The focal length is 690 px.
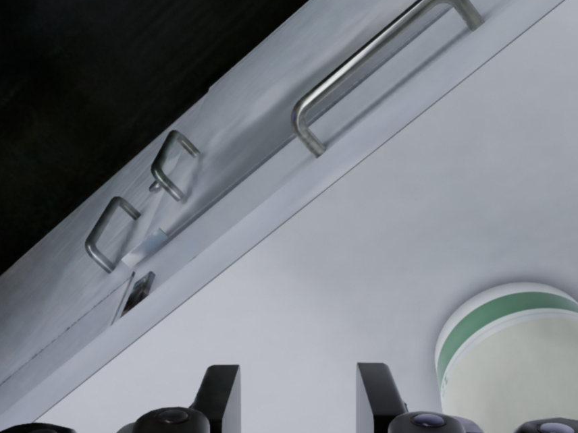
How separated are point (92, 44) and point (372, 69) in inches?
29.25

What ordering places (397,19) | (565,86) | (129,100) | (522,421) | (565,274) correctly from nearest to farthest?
(522,421) < (565,86) < (565,274) < (397,19) < (129,100)

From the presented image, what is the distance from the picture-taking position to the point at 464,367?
8.90 inches

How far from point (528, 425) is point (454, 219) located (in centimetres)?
14.6

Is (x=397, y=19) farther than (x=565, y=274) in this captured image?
Yes

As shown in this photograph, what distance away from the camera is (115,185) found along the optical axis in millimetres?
923

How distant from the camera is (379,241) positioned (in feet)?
0.810

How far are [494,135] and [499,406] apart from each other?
0.090m

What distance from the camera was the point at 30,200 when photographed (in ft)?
3.779

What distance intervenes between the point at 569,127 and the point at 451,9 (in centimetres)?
19.5

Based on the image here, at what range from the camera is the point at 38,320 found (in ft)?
1.926

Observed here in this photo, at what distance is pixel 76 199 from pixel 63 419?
0.920m

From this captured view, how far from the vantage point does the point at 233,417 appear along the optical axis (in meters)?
0.135

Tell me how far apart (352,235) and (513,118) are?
68 millimetres

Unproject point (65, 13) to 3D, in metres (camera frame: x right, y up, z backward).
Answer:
(-0.333, 0.303, -1.034)

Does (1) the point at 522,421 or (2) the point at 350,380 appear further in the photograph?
(2) the point at 350,380

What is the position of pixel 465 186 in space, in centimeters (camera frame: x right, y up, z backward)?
(6.1, 1.0, -23.9)

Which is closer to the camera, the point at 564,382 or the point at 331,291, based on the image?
the point at 564,382

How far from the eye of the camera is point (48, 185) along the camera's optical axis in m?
1.141

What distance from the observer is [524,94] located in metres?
0.226

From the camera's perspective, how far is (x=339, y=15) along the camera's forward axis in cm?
65.7

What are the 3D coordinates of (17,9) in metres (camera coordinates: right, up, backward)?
(-0.402, 0.308, -1.032)

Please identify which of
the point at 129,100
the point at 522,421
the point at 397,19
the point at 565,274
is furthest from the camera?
the point at 129,100
